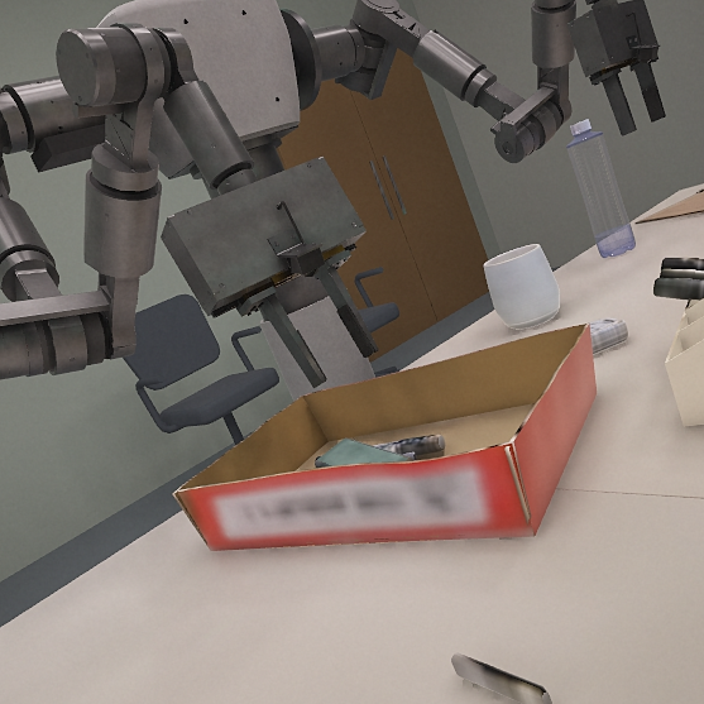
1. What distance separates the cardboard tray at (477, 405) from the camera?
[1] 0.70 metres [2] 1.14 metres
1
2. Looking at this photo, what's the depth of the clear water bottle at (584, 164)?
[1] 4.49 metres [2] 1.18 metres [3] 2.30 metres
2
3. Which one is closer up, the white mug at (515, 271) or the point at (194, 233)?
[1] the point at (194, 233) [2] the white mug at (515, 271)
1
